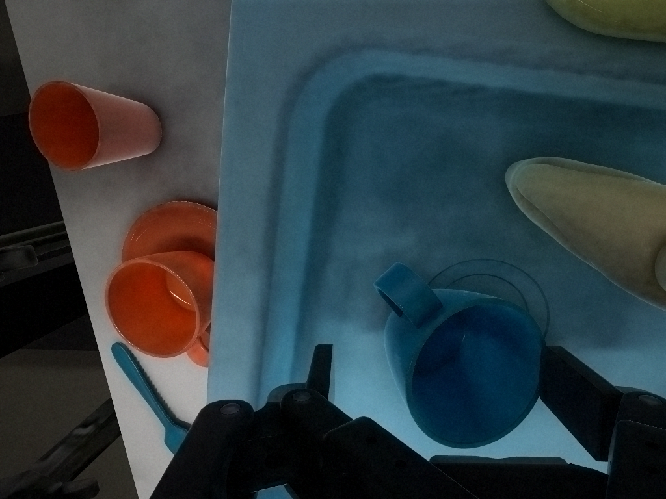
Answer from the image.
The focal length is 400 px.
I'm about to grab the blue cup at <467, 352>. How wide is it? Roughly 6.2cm.
how wide would u say the orange cup at <78, 140> is Roughly 4.0cm.
Who is nearer to the camera, the blue cup at <467, 352> or the orange cup at <78, 140>? The blue cup.
